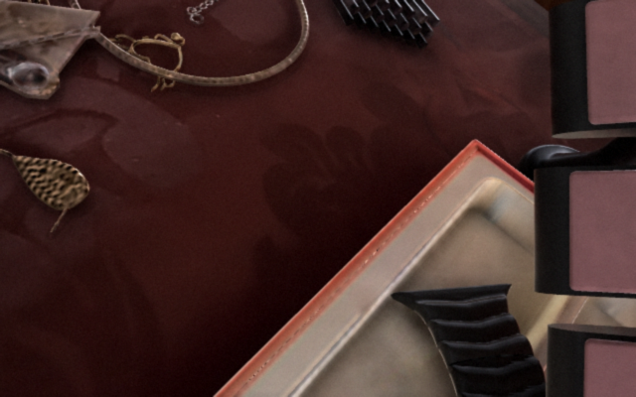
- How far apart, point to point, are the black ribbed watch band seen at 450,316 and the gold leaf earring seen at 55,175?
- approx. 113 millimetres
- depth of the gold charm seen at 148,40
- approx. 229 millimetres
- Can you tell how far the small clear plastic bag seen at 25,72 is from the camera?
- approx. 201 millimetres
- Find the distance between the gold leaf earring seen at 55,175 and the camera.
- approx. 186 millimetres
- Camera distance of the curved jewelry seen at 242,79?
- approx. 228 millimetres
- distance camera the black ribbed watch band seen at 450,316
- approx. 183 millimetres
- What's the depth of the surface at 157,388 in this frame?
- approx. 165 millimetres
